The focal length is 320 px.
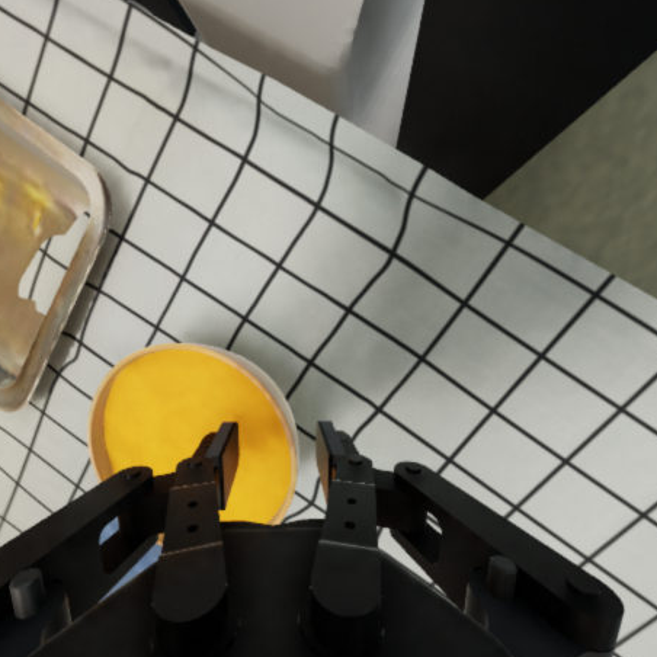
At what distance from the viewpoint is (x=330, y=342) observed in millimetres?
194

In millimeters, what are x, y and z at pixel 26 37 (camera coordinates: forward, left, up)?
(199, 185, 173)

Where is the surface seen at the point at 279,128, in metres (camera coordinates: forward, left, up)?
(0.187, 0.029, 0.104)

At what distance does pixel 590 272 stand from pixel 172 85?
0.24m

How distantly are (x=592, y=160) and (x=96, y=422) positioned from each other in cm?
105.4

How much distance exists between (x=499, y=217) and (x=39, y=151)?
10.37 inches

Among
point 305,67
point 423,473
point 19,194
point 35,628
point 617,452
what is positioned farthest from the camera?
point 305,67

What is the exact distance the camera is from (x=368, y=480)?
0.10m

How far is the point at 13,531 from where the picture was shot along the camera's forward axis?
0.762ft

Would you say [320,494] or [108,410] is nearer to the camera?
[108,410]

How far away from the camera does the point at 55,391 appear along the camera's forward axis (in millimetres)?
217

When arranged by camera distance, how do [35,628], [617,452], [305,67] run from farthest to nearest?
[305,67] → [617,452] → [35,628]

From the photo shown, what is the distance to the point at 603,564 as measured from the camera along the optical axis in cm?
18.7

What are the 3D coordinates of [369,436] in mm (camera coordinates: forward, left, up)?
(195, -23, -69)

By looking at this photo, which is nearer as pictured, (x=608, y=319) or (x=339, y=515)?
(x=339, y=515)

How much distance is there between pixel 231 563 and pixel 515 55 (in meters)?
0.35

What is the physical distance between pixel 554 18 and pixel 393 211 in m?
0.16

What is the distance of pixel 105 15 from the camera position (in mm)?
194

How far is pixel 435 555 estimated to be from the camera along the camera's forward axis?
0.09m

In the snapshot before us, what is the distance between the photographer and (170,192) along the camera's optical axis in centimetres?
19.7

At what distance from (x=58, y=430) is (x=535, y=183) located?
1.00 metres

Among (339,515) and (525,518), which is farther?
(525,518)

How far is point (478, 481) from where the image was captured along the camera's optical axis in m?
0.19
